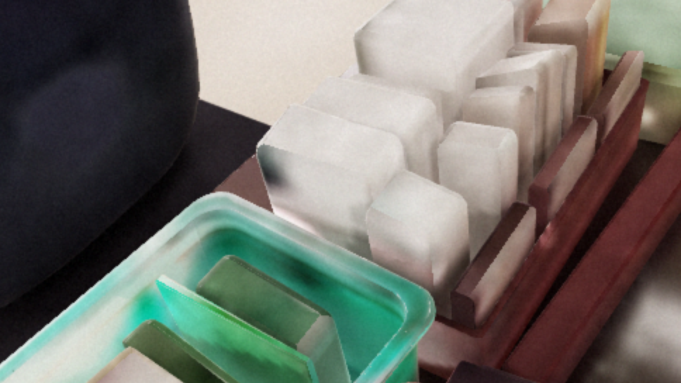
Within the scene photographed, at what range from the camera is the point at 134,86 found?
2.285 ft

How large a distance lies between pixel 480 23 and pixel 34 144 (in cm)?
46.8

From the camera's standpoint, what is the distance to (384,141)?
24.0 centimetres

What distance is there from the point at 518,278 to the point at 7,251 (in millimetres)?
522

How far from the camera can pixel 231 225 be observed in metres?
0.265

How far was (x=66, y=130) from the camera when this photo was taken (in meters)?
0.650

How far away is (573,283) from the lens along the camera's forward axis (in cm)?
25.8

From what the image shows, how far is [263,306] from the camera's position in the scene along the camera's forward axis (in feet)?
0.776

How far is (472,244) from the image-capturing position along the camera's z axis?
0.884 ft

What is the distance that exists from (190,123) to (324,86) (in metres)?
0.568

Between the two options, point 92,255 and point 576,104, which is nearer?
point 576,104

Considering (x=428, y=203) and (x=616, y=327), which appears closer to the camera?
(x=428, y=203)

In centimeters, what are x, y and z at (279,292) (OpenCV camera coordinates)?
(-1.9, 3.2, 24.0)

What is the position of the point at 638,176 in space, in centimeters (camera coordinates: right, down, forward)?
(12.7, -0.6, 32.1)

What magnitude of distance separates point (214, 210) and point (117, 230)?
0.558 metres

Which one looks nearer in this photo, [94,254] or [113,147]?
[113,147]

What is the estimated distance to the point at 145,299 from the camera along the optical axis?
0.832ft
